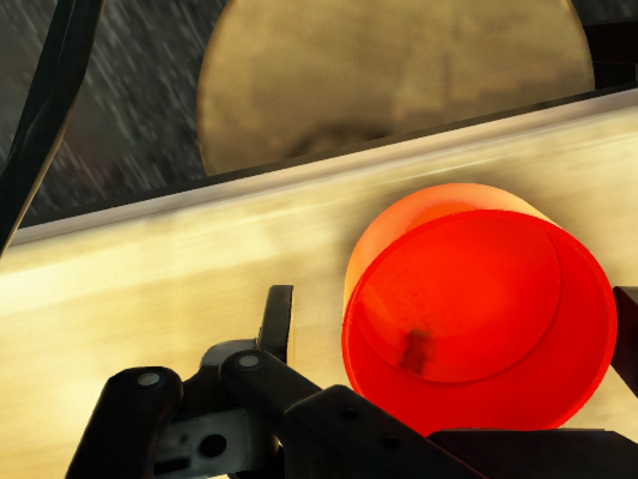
Using depth, how far is the point at x=296, y=54 from the point at x=170, y=105?
Roughly 73.5cm
Tell me how far into the scene the point at x=163, y=74 sits, measured from the camera.
Roughly 112.4cm
I'd like the distance from the camera to the point at x=248, y=323.
Roughly 19.2cm
From the camera, how far is the point at x=536, y=367?
Roughly 17.8cm
